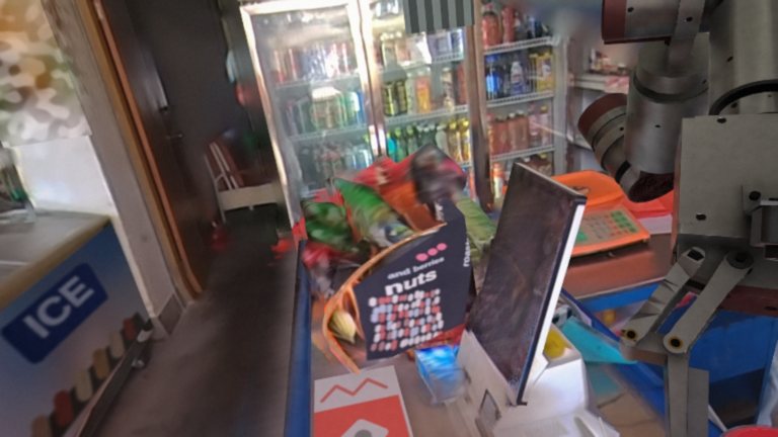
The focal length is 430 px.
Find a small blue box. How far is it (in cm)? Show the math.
Position in the image: (434, 370)
Edge pixels: (428, 348), (453, 397)
Apparent span = sqrt((453 - 428)^2 + (397 - 348)^2) = 55 px
Real span: about 8.7 cm
Depth = focal length * real span / apparent span = 430 * 8.7 / 55 = 68.0 cm
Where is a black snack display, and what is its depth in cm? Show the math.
Position in the image: (408, 273)
Edge pixels: (323, 321), (469, 251)
Apparent span = sqrt((469 - 323)^2 + (321 - 251)^2) = 162 px
Real span: about 29.9 cm
Depth = focal length * real span / apparent span = 430 * 29.9 / 162 = 79.4 cm
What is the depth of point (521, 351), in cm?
50.5
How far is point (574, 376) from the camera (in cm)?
51.8
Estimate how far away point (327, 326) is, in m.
0.784
